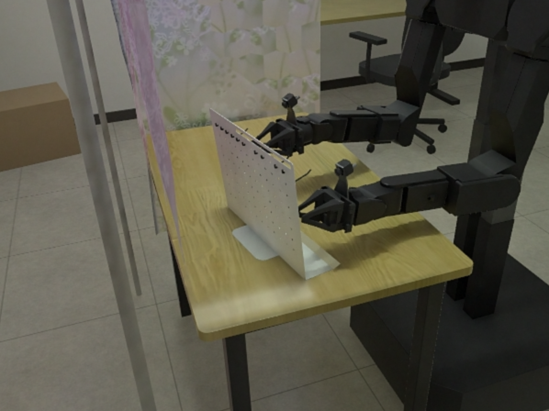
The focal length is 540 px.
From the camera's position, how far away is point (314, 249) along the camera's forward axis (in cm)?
118.3

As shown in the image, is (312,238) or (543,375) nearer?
(312,238)

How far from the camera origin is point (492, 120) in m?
1.21

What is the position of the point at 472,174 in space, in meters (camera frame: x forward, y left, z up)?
(1.188, -0.435, 0.068)

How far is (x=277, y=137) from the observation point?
1277 mm

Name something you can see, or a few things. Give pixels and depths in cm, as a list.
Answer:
- white pegboard [308,267]: 113.0 cm

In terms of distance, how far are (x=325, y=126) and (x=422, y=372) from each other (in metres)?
0.64

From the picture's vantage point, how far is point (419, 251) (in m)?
1.17

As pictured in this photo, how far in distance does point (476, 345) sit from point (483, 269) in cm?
22.6

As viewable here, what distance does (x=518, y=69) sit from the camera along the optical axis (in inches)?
44.10

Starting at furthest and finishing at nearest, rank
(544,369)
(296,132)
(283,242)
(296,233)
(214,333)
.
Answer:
(544,369)
(296,132)
(283,242)
(296,233)
(214,333)

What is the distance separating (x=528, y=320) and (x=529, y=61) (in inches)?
35.99

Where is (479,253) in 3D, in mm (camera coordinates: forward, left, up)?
(1595, -605, -142)

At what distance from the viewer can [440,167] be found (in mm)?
1221

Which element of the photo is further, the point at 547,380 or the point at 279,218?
the point at 547,380

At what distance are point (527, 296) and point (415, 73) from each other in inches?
33.73

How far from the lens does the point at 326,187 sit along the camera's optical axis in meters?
1.14

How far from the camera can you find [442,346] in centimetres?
160.1
